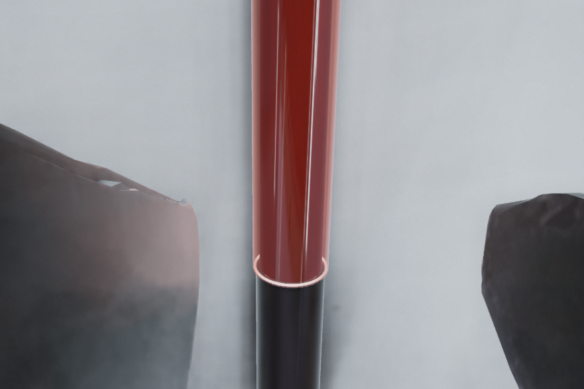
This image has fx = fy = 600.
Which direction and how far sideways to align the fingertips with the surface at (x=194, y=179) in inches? 0.9 inches to the left.
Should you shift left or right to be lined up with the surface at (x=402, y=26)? Right.
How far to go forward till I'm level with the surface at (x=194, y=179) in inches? Approx. 1.4 inches.
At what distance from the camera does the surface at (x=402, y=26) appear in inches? Approx. 4.4 inches.
